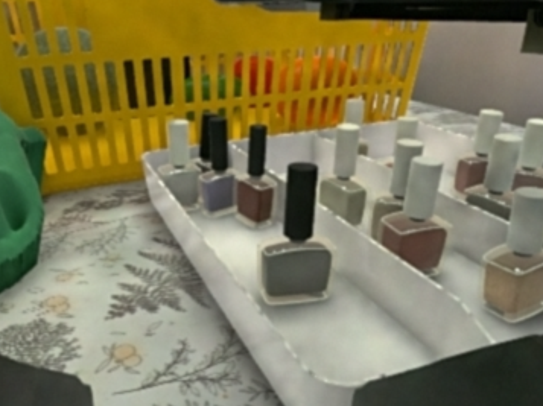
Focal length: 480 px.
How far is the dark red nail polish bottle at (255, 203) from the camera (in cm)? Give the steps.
True size ~ 3.5 cm
Edge pixels: (255, 176), (255, 227)
Apparent size = 227 - 176 = 51 px
Distance from the camera = focal length * true size / apparent size = 480 * 3.5 / 51 = 32.9 cm
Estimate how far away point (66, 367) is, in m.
0.21
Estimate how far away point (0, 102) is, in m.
0.36
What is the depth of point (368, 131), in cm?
44.8
